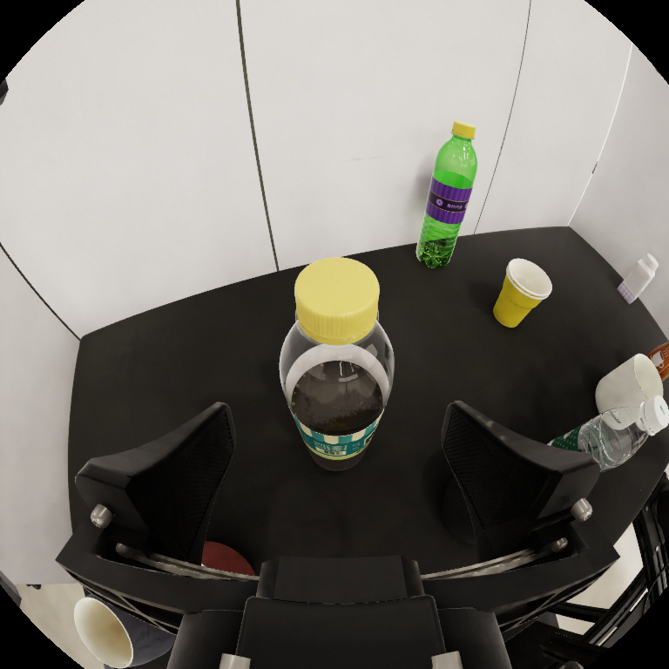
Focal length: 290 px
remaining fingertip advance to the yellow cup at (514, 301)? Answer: 24.0 cm
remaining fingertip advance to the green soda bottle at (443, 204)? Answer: 28.9 cm
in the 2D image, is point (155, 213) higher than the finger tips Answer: yes
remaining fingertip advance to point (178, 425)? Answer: 15.4 cm
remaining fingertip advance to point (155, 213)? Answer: 22.8 cm
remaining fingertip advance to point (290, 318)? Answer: 28.4 cm
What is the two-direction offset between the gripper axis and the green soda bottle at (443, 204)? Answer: right 15.0 cm / up 14.1 cm
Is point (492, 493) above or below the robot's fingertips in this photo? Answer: below
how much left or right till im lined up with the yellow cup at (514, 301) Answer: right 24.7 cm
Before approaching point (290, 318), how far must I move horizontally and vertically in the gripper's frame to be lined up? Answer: left 6.5 cm / down 2.5 cm
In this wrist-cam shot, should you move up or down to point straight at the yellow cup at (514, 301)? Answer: up
